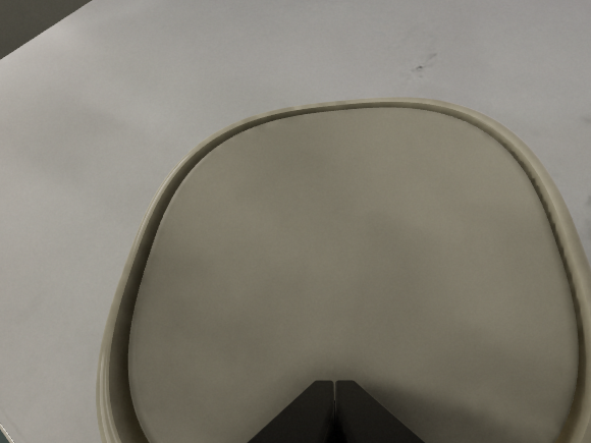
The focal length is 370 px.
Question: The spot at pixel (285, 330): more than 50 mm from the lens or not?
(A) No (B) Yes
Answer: B

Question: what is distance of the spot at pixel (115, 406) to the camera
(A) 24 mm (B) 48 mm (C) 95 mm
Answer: C

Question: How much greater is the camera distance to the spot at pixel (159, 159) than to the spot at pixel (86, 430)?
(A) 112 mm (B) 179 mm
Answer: A

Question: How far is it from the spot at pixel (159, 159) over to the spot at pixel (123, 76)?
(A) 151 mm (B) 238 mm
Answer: A

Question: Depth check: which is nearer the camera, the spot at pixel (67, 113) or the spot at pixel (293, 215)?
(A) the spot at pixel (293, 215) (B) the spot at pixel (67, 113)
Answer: A

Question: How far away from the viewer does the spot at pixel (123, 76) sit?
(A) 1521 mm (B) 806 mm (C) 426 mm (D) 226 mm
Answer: C

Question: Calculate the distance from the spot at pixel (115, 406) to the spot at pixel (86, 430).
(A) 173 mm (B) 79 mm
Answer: A

